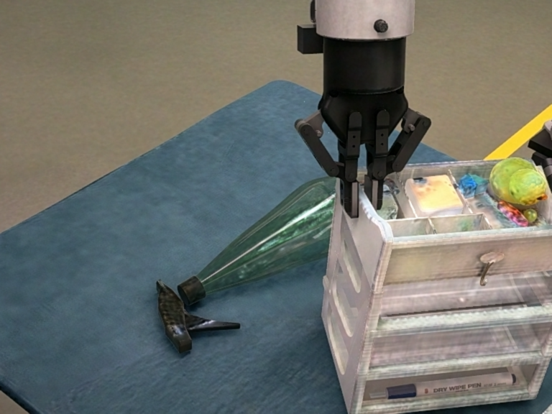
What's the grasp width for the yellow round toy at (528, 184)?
0.059 meters, roughly.
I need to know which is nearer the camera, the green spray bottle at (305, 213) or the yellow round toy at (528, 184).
Pretty sure it's the yellow round toy.
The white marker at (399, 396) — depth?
About 0.934 meters from the camera.
